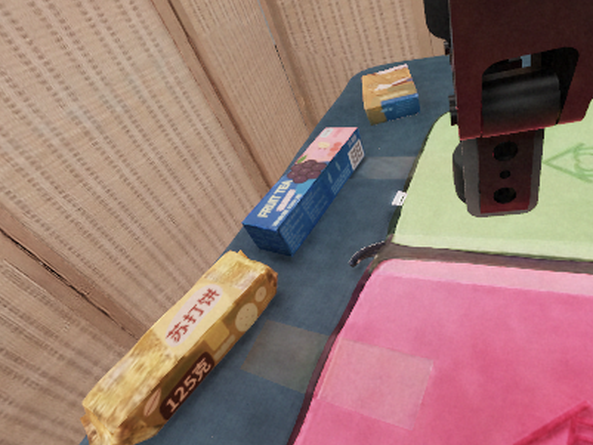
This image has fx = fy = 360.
depth from camera for the golden snack package at (108, 408)
Tell me briefly.
Answer:
29.0 centimetres, roughly.
When you look at this picture and think about how far things are from the camera, which would you say is nearer, the point at (293, 68) or the point at (435, 286)? Tell me briefly.
Answer:
Should be the point at (435, 286).
Roughly how far is the point at (130, 37) from the golden snack package at (108, 408) in the actual scene? Answer in a sentence.
Answer:
I'd say 67.7 centimetres.
Depth comparison between the point at (326, 422) and the point at (200, 374): which is farther? Answer in a sentence.
Answer:
The point at (200, 374) lies farther out.
Report the depth value at the point at (114, 237). Tell me briefly.
Answer:
80.8 centimetres.
